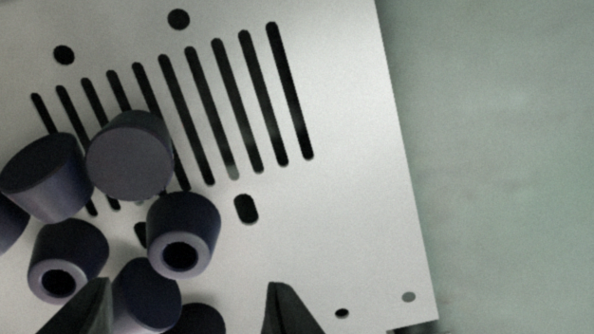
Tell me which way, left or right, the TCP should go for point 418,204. Right
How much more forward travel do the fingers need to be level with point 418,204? About 0.042 metres
